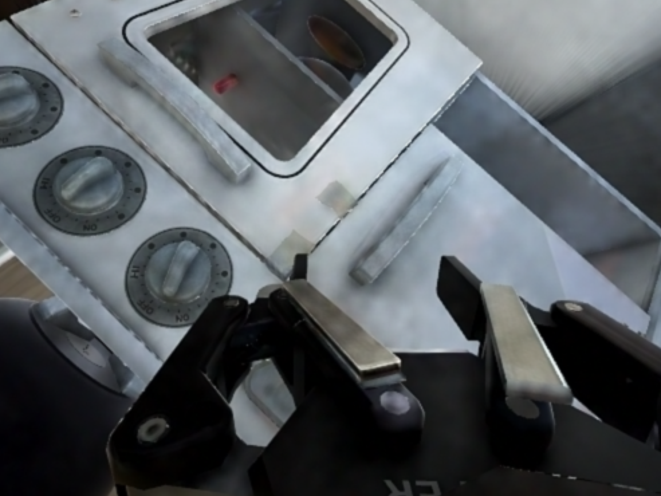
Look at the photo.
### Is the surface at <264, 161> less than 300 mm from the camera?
yes

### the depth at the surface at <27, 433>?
163 mm

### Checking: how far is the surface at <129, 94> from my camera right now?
204 mm

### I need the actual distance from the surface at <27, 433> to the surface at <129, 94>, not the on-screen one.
200 mm

